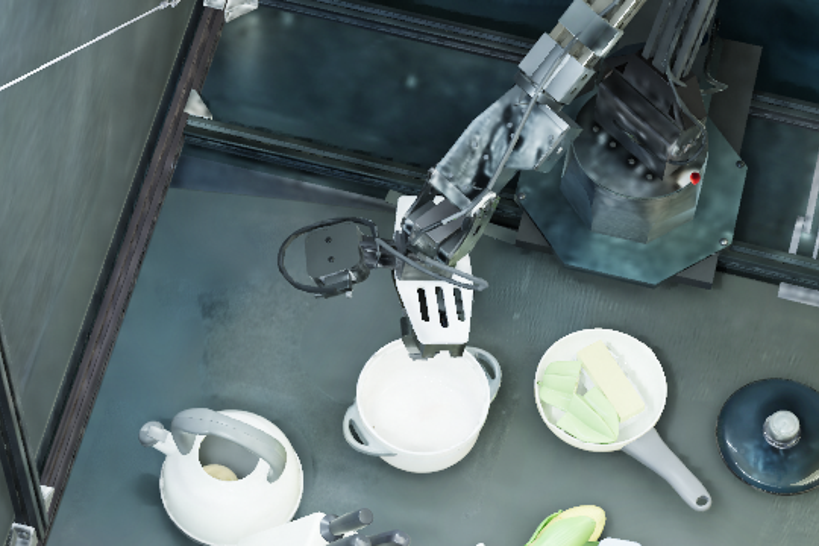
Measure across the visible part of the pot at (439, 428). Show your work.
Real span ≈ 11.9 cm
Edges: (359, 374), (482, 426)
Span in pixels = sqrt((482 - 359)^2 + (426 - 374)^2) = 134 px
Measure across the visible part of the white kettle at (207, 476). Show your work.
Real span ≈ 12.1 cm
Edges: (160, 495), (291, 445)
Span in pixels = sqrt((291 - 160)^2 + (495 - 445)^2) = 140 px
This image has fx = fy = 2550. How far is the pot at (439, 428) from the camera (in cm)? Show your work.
Distance = focal length * real span / span in pixels = 2550 * 11.9 / 134 = 226.5 cm
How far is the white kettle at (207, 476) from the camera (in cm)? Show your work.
Distance = focal length * real span / span in pixels = 2550 * 12.1 / 140 = 220.4 cm
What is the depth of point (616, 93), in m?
2.257
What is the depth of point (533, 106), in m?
2.020
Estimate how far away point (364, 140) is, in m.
2.419
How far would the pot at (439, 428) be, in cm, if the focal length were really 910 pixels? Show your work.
Distance = focal length * real span / span in pixels = 910 * 11.9 / 134 = 80.8 cm
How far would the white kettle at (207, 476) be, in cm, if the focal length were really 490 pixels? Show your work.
Distance = focal length * real span / span in pixels = 490 * 12.1 / 140 = 42.4 cm
